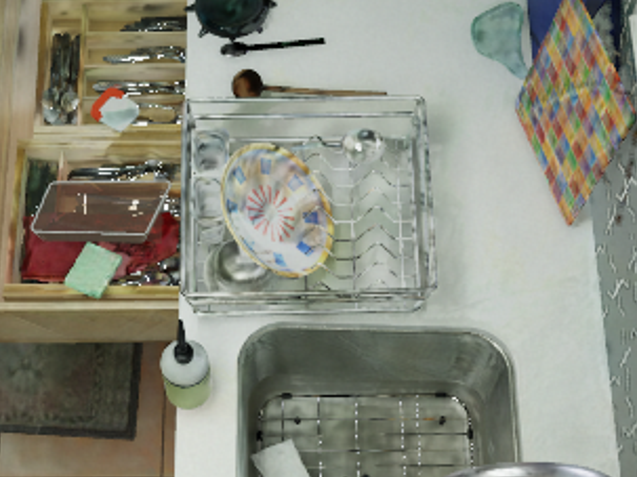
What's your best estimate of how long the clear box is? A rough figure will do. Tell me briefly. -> I'd guess 0.2 meters.
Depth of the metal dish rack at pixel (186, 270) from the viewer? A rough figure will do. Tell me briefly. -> I'd estimate 2.1 meters.
